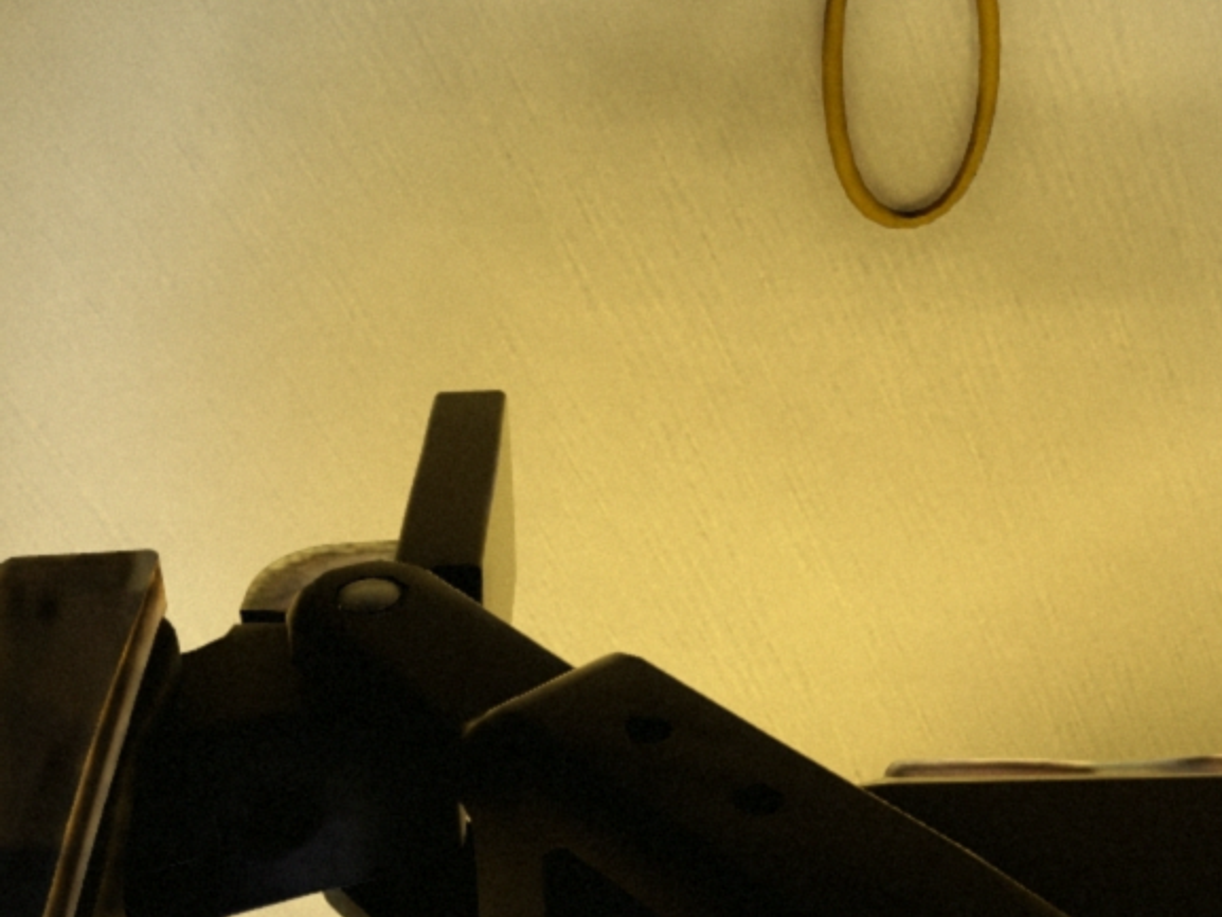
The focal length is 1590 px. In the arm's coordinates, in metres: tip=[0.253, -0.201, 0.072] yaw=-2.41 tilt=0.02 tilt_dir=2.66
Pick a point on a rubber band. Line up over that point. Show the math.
Rubber band: at (987, 66)
Spot straight below the gripper: (826, 184)
Error right in the image ≈ 0.022 m
Error up in the image ≈ 0.019 m
Image right, in the arm's axes = (cos(yaw), sin(yaw)) = (cos(-2.41), sin(-2.41)) = (-0.744, -0.668)
Image up, in the arm's axes = (-sin(yaw), cos(yaw)) = (0.668, -0.744)
Move = error right × image right + error up × image up = 0.022 × (-0.744, -0.668) + 0.019 × (0.668, -0.744) = (-0.004, -0.029) m
Target = tip + move = (0.253, -0.201) + (-0.004, -0.029) = (0.249, -0.230) m
Distance to move = √((-0.004)² + (-0.029)²) = 0.029 m
Lined up already (within 0.02 m)? 0.029 ≥ 0.02, so no
